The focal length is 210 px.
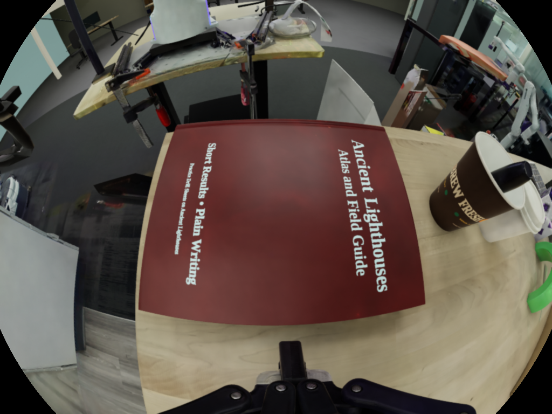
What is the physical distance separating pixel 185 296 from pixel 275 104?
1672 millimetres

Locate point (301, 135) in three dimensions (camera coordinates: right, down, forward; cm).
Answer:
(2.6, -7.2, 19.8)

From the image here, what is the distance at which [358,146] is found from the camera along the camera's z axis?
0.638 ft

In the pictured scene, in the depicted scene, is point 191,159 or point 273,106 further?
point 273,106

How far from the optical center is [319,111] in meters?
1.00

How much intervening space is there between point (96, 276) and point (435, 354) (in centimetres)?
160.6

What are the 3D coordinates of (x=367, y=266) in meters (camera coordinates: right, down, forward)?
(0.072, 0.046, 0.148)

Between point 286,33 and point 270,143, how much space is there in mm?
447

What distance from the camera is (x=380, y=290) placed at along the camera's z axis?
0.459 ft

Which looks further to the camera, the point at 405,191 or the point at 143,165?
the point at 143,165

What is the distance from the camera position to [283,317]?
0.13 meters

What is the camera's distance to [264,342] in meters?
0.16

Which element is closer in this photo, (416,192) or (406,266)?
(406,266)

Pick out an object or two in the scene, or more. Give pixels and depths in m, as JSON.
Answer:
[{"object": "paper cup", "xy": [453, 205], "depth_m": 0.165}, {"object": "book", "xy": [264, 223], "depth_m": 0.162}]

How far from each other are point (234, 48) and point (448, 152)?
1.602 feet

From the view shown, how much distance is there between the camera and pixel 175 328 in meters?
0.16

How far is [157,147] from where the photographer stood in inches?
53.84

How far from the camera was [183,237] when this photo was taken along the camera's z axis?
0.512 feet
